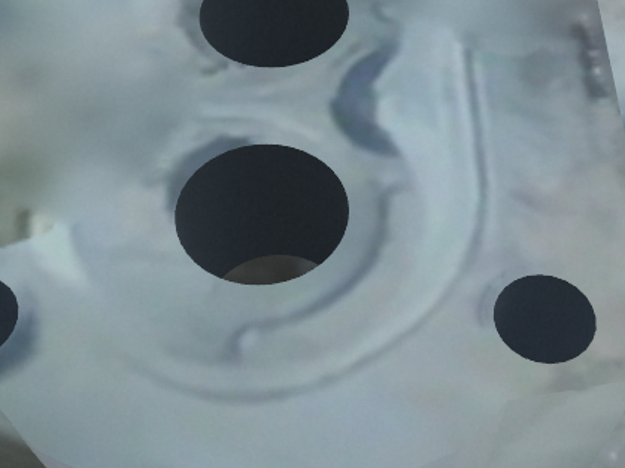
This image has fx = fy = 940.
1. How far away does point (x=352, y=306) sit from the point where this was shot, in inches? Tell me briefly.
Close to 4.6 inches.
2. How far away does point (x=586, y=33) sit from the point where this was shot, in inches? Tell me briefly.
Close to 5.6 inches.
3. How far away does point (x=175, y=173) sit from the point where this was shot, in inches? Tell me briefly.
Close to 5.1 inches.
